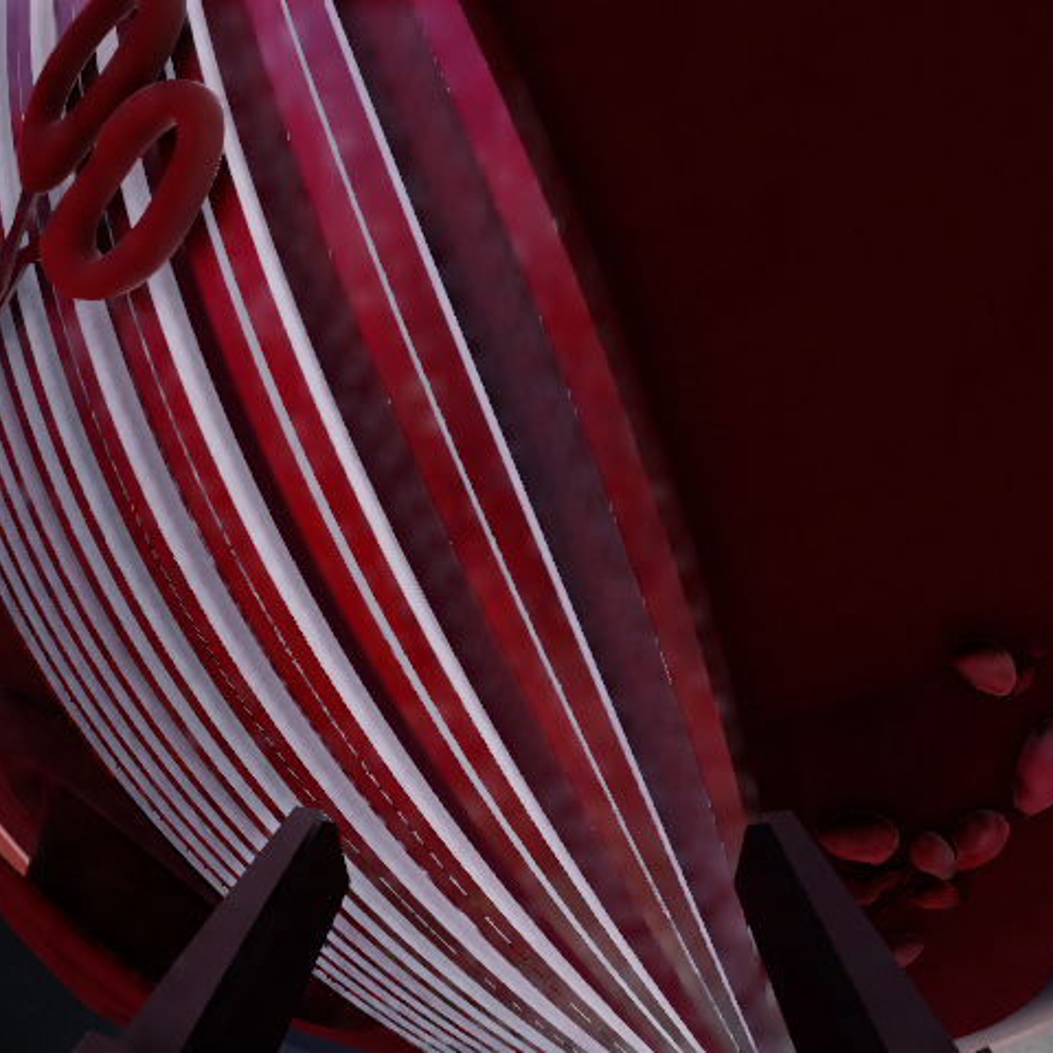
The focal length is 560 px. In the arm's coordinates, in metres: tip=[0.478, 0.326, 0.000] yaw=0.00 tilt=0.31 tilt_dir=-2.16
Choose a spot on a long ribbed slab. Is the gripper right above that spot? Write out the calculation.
Long ribbed slab: at (308, 286)
Going straight down, the gripper lands at: (603, 586)
Offset right in the image ≈ -0.050 m
Offset up in the image ≈ 0.074 m
Image right, in the arm's axes = (cos(yaw), sin(yaw)) = (cos(0.00), sin(0.00)) = (1.000, 0.000)
Image up, in the arm's axes = (-sin(yaw), cos(yaw)) = (0.000, 1.000)
Move = offset right × image right + offset up × image up = -0.050 × (1.000, 0.000) + 0.074 × (0.000, 1.000) = (-0.050, 0.074) m
Goal = tip + move = (0.478, 0.326) + (-0.050, 0.074) = (0.428, 0.400) m
Distance to move = √((-0.050)² + 0.074²) = 0.089 m
Lined up (within 0.02 m)? 0.089 ≥ 0.02, so no
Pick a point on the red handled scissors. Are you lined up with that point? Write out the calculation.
Red handled scissors: at (44, 156)
Going straight down, the gripper lands at: (603, 586)
Offset right in the image ≈ -0.105 m
Offset up in the image ≈ 0.113 m
Image right, in the arm's axes = (cos(yaw), sin(yaw)) = (cos(0.00), sin(0.00)) = (1.000, 0.000)
Image up, in the arm's axes = (-sin(yaw), cos(yaw)) = (0.000, 1.000)
Move = offset right × image right + offset up × image up = -0.105 × (1.000, 0.000) + 0.113 × (0.000, 1.000) = (-0.105, 0.113) m
Goal = tip + move = (0.478, 0.326) + (-0.105, 0.113) = (0.373, 0.439) m
Distance to move = √((-0.105)² + 0.113²) = 0.154 m
Lined up (within 0.02 m)? 0.154 ≥ 0.02, so no
